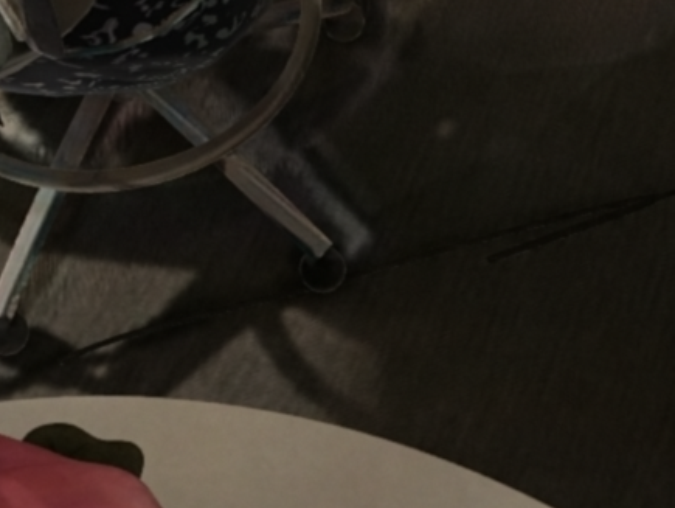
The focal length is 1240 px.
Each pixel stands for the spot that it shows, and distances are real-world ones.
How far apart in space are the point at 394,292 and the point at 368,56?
0.376 metres

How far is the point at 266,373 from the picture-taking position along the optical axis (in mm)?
1547

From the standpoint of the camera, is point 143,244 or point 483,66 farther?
point 483,66

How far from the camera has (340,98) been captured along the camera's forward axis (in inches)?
68.68

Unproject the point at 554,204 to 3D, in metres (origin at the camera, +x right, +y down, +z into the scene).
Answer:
(0.284, -0.067, 1.673)

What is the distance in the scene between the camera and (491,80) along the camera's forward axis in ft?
5.794

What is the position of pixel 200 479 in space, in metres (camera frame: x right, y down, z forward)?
(-0.074, 0.121, 0.675)

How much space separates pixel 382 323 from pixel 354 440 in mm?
897

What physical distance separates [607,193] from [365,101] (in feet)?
1.139

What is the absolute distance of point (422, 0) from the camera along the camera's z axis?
1.831 meters

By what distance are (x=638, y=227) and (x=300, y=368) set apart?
0.482 metres

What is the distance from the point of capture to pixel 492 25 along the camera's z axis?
1812 mm

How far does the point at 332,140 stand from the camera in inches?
67.37

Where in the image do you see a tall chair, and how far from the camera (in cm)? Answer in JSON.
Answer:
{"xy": [329, 263], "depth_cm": 155.3}

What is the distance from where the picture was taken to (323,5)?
1.695m

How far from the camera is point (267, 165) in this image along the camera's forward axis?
1.689 m
